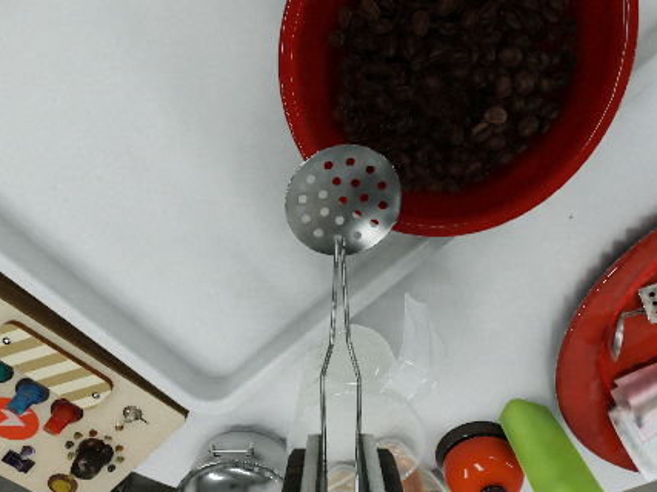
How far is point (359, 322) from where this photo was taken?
303 millimetres

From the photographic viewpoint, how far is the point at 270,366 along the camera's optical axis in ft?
0.920

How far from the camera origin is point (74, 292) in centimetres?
26.8

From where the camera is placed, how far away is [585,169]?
0.857 feet

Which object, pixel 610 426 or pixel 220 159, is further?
pixel 610 426

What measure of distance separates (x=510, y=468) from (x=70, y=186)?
380 millimetres

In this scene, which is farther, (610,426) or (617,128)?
(610,426)

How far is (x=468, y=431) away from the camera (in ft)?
1.099

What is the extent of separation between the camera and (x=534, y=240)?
0.279 metres

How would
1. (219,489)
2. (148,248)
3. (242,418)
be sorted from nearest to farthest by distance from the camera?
1. (148,248)
2. (219,489)
3. (242,418)

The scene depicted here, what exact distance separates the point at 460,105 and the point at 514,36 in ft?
0.129

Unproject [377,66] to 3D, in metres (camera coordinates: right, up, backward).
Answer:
(0.027, 0.098, -0.217)

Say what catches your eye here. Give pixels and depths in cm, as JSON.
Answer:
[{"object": "metal slotted spoon", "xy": [357, 169], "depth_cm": 15.4}]

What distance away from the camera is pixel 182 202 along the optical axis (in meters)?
0.261

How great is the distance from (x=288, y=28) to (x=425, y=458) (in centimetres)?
35.5

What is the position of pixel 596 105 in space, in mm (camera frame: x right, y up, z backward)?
(131, 69, -194)

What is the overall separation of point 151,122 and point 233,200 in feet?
0.219

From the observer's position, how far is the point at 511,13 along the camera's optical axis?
19.3cm
